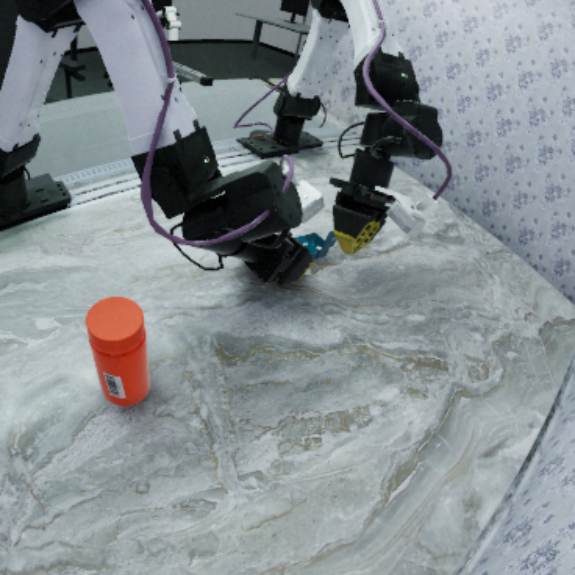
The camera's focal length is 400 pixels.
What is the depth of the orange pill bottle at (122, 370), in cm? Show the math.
True span ~ 4.8 cm
Endpoints: (98, 375), (148, 366)
Span in pixels = sqrt((148 - 98)**2 + (375 - 366)**2) = 51 px
Distance = focal length * true span / span in pixels = 400 * 4.8 / 51 = 37.6 cm
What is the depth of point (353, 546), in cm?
32.3
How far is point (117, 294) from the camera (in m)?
0.486
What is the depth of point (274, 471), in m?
0.367
